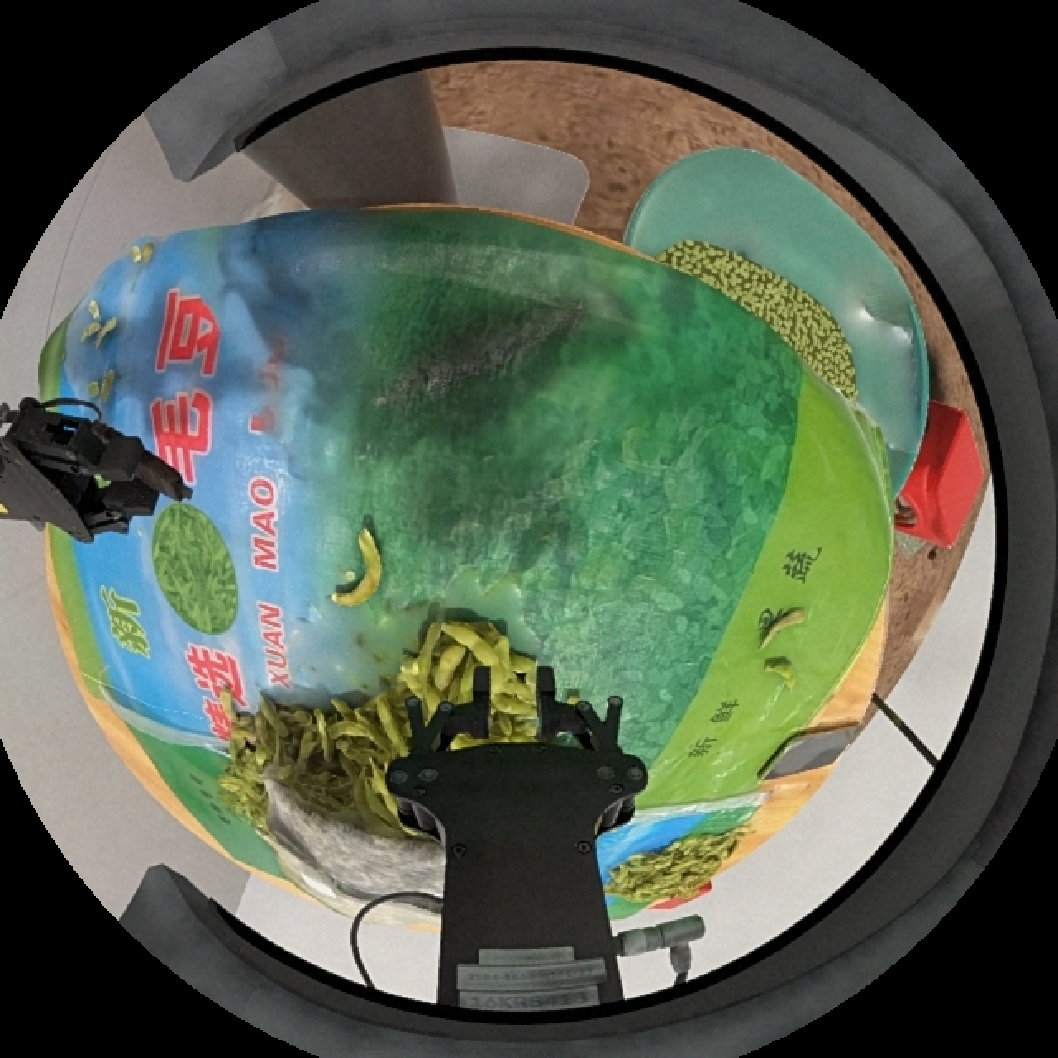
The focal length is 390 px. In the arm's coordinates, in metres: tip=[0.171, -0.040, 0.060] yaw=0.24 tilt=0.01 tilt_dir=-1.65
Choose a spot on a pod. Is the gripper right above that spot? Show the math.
Pod: at (369, 557)
Spot straight below the gripper: (511, 610)
Error right in the image ≈ -0.086 m
Error up in the image ≈ 0.037 m
Image right, in the arm's axes = (cos(yaw), sin(yaw)) = (cos(0.24), sin(0.24)) = (0.971, 0.238)
Image up, in the arm's axes = (-sin(yaw), cos(yaw)) = (-0.238, 0.971)
Move = error right · image right + error up · image up = -0.086 · (0.971, 0.238) + 0.037 · (-0.238, 0.971) = (-0.092, 0.015) m
Target = tip + move = (0.171, -0.040) + (-0.092, 0.015) = (0.079, -0.025) m
Length of the move = √((-0.092)² + 0.015²) = 0.093 m
Lined up (within 0.02 m)? 0.093 ≥ 0.02, so no
